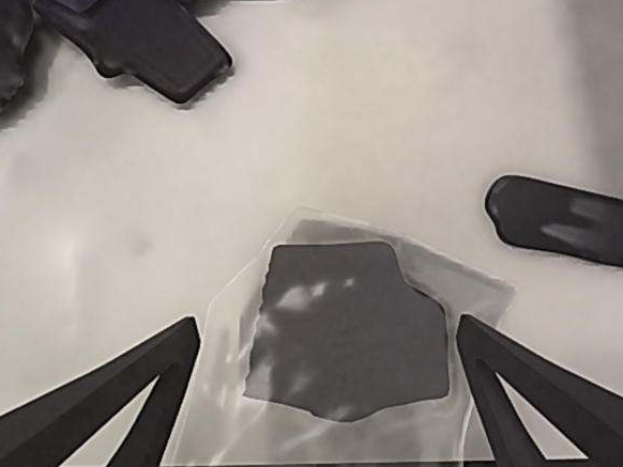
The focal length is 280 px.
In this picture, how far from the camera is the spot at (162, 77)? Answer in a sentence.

The picture puts the spot at (162, 77) at a depth of 147mm.

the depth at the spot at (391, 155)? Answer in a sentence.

The spot at (391, 155) sits 140mm from the camera.

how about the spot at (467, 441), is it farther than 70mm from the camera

yes

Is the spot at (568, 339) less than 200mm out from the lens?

yes

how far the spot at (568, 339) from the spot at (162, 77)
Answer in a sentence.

The real-world distance between the spot at (568, 339) and the spot at (162, 77) is approximately 234mm.

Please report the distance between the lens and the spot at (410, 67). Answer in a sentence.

Relative to the camera, the spot at (410, 67) sits at a depth of 144mm.

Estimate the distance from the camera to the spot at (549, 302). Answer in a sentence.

Seen from the camera, the spot at (549, 302) lies at a depth of 125mm.

